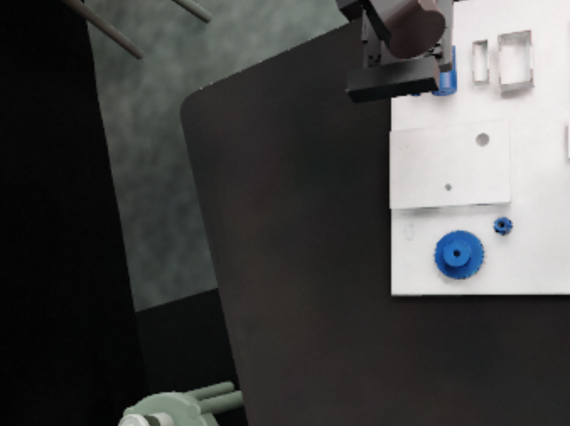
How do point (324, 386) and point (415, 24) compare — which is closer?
point (415, 24)

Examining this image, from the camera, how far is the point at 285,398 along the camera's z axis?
38.40 inches

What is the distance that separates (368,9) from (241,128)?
1.379 ft

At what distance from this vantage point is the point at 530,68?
87.6 centimetres

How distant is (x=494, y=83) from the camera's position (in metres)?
0.904

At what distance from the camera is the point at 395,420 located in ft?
2.964

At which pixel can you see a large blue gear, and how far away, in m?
(466,241), 0.879 m

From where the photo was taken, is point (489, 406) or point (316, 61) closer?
point (489, 406)

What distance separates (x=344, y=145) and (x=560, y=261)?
0.325 metres

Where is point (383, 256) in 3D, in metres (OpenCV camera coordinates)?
(0.133, 0.059, 0.943)

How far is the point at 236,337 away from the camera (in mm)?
1024

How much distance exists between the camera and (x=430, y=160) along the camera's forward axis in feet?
2.988

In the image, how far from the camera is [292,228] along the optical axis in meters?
1.009

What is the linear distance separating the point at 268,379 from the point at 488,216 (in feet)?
1.243

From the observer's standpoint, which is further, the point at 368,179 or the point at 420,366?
the point at 368,179

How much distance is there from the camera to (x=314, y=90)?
102.6cm

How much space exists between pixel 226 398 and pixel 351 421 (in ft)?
1.865

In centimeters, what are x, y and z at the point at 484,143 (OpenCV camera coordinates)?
(25.2, -8.7, 89.8)
